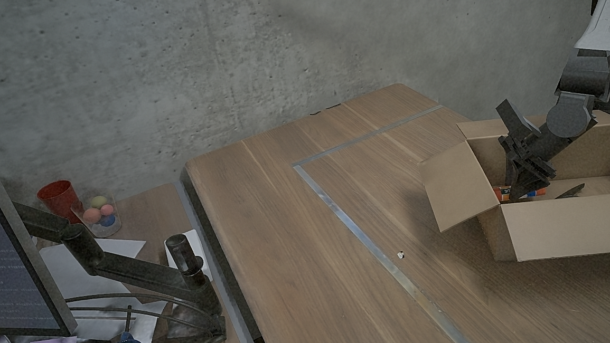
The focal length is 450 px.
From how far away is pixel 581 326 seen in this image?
67.2 centimetres

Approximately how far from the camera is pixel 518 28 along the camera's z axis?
158.6cm

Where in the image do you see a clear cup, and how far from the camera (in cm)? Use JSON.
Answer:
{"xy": [103, 221], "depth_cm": 110.5}

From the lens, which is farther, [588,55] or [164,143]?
[164,143]

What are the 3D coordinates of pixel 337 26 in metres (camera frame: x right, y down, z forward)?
(0.093, -0.420, 1.294)

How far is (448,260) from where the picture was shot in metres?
0.821

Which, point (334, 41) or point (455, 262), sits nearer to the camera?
point (455, 262)

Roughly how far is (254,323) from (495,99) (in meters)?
1.270

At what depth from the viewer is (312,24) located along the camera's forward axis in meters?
1.260

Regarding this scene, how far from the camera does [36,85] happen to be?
41.46 inches

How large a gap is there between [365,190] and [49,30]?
798 millimetres

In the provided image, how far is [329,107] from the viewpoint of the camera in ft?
4.605

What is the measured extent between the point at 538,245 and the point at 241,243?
569mm

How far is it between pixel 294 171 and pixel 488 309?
1.911ft

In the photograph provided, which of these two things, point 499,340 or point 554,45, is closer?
point 499,340

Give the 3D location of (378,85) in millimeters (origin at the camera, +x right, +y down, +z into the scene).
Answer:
(239, -279, 1451)

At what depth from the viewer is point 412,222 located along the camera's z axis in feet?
3.019

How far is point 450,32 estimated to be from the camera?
147.1 centimetres
